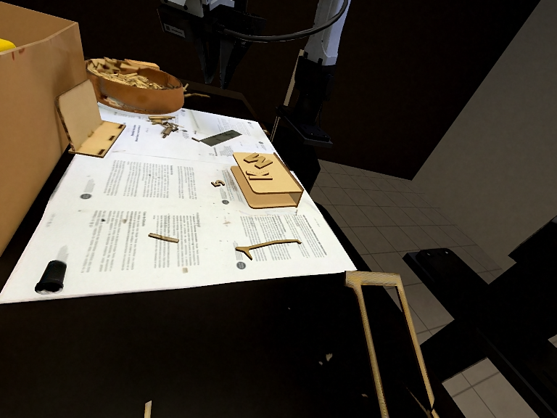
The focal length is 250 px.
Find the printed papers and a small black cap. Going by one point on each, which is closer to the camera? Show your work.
Printed papers: pixel (133, 141), depth ≈ 35.3 cm
Small black cap: pixel (52, 279), depth ≈ 16.6 cm
Compare the depths: 16.6 < 35.3
Answer: small black cap
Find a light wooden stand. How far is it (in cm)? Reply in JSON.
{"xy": [75, 117], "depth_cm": 29.3}
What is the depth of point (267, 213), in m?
0.314
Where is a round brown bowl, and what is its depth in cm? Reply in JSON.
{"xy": [163, 100], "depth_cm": 42.5}
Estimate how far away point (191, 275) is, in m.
0.214
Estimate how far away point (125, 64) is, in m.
0.485
